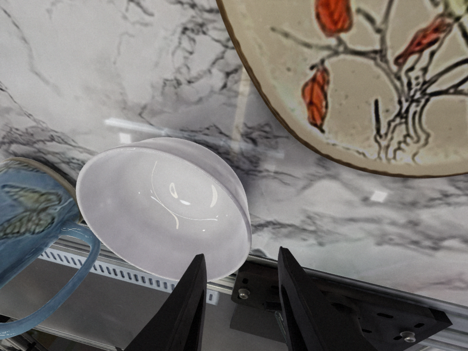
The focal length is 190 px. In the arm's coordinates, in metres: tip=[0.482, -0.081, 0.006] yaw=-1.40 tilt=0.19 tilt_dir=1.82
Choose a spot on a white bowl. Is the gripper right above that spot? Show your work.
White bowl: pixel (182, 180)
Where the gripper would land: (244, 221)
Error right in the picture ≈ -0.052 m
Error up in the picture ≈ 0.008 m
Picture right, in the arm's axes = (cos(yaw), sin(yaw)) = (cos(-1.40), sin(-1.40)) = (0.170, -0.985)
Picture up, in the arm's axes = (-sin(yaw), cos(yaw)) = (0.985, 0.170)
Move = error right · picture right + error up · picture up = -0.052 · (0.170, -0.985) + 0.008 · (0.985, 0.170) = (-0.001, 0.053) m
New position = tip + move = (0.482, -0.081) + (-0.001, 0.053) = (0.481, -0.028) m
Distance to move = √((-0.001)² + 0.053²) = 0.053 m
Lined up (within 0.02 m)? 0.053 ≥ 0.02, so no
